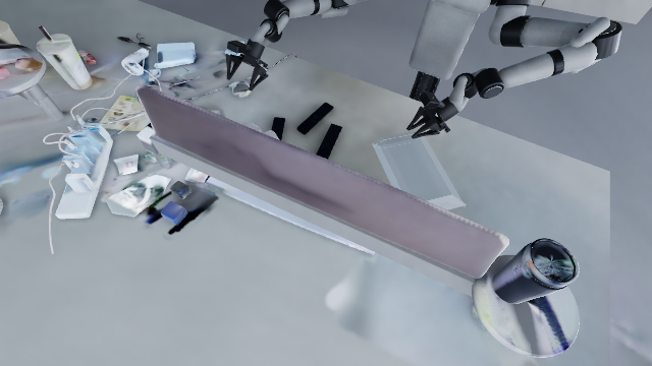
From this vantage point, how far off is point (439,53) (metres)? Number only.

1.230

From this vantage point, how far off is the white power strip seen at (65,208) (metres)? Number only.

0.863

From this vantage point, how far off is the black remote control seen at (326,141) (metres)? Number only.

1.040

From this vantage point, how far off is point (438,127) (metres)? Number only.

0.979

